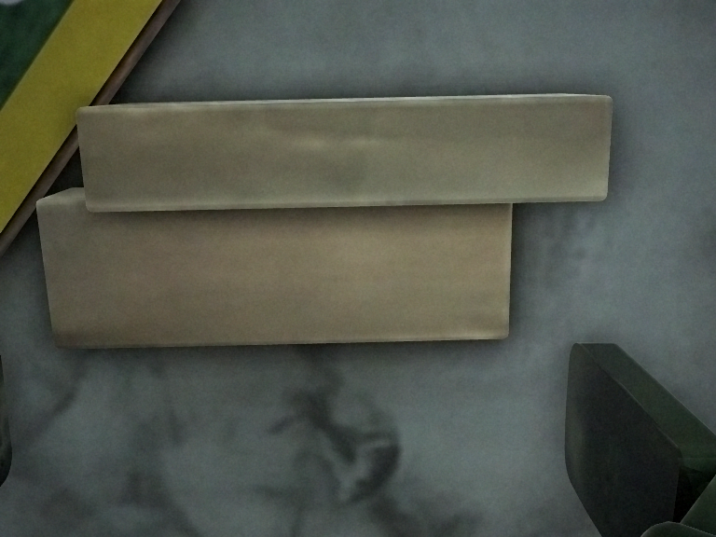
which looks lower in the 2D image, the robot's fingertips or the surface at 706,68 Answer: the robot's fingertips
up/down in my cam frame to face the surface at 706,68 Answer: up
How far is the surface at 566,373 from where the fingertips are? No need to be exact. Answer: 5 centimeters
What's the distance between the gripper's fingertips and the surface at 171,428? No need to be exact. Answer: 3 centimeters
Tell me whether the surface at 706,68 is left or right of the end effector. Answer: right
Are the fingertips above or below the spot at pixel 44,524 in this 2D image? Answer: above
